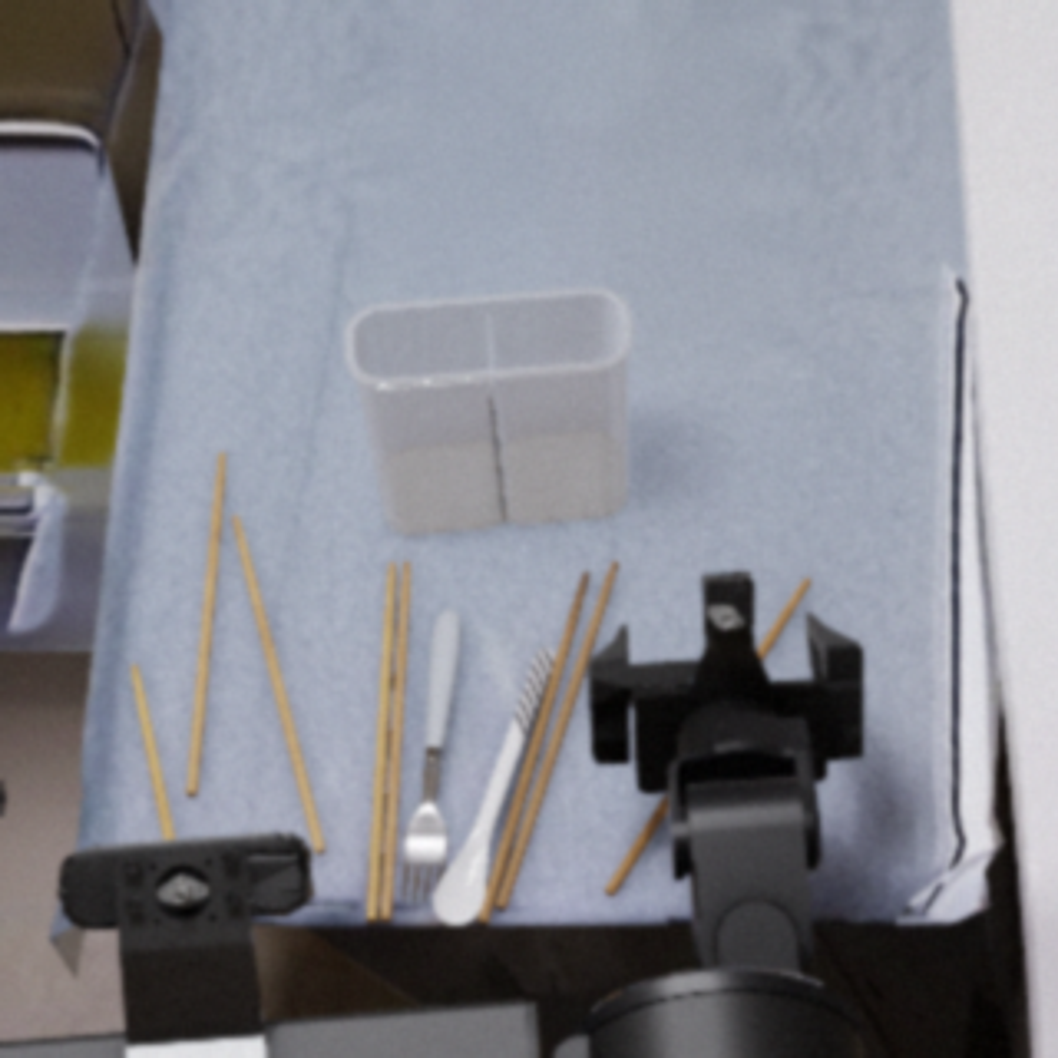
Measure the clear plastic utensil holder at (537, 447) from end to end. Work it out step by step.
Actual size: about 15.0 cm
Endpoints: (364, 422), (627, 401)
Size in the image = sqrt((627 - 364)^2 + (422 - 401)^2) = 264 px
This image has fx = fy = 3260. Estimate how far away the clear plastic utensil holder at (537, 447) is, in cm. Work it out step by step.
Depth = focal length * actual size / size in the image = 3260 * 15.0 / 264 = 185.2 cm
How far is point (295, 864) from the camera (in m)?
1.25
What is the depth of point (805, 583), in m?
1.93
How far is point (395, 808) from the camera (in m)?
1.83
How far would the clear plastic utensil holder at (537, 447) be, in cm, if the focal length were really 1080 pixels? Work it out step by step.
Depth = focal length * actual size / size in the image = 1080 * 15.0 / 264 = 61.4 cm
